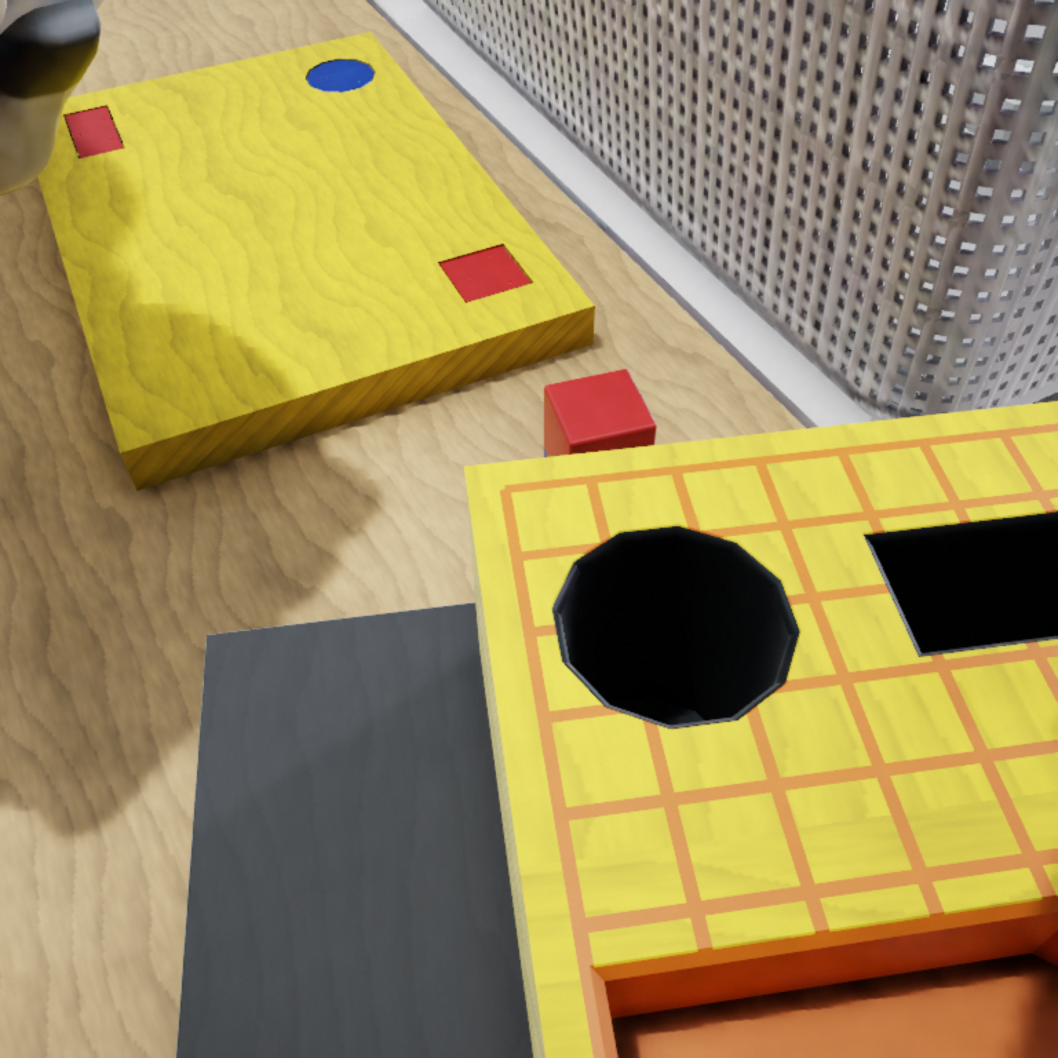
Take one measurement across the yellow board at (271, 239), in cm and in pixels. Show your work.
Actual span ≈ 11.0 cm
Edge pixels: (75, 303), (484, 171)
Span in pixels = √((484 − 75)² + (303 − 171)²) = 430 px
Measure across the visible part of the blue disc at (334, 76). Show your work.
Actual span ≈ 2.0 cm
Edge pixels: (308, 76), (374, 76)
Span in pixels = 374 − 308 = 66 px
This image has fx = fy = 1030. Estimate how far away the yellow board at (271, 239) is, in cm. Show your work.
Distance from the camera = focal length × actual span ÷ span in pixels = 1030 × 11.0 ÷ 430 = 26.3 cm
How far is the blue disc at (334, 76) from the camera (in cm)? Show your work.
Distance from the camera = focal length × actual span ÷ span in pixels = 1030 × 2.0 ÷ 66 = 31.2 cm
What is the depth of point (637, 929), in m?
0.08
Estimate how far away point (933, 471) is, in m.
0.11
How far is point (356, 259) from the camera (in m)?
0.25
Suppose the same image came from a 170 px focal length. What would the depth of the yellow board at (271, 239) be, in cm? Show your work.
Distance from the camera = focal length × actual span ÷ span in pixels = 170 × 11.0 ÷ 430 = 4.3 cm
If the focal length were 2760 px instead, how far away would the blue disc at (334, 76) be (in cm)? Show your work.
Distance from the camera = focal length × actual span ÷ span in pixels = 2760 × 2.0 ÷ 66 = 83.6 cm
